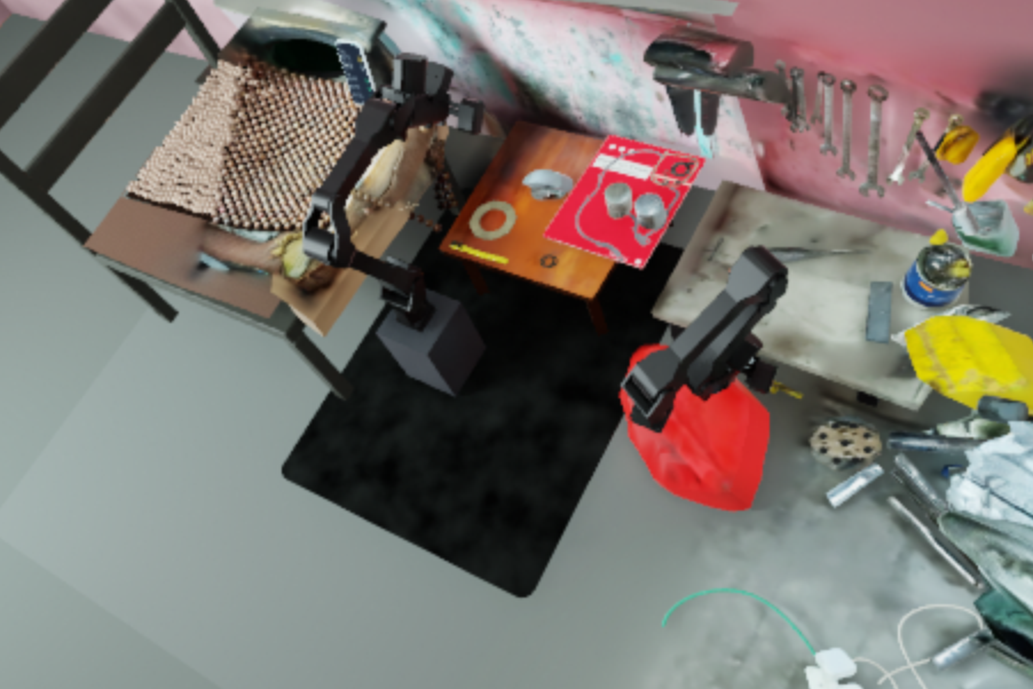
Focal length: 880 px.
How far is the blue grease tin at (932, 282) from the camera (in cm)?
160.1
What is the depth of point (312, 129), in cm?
201.9
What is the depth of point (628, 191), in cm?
184.1
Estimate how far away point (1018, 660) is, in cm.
147.7
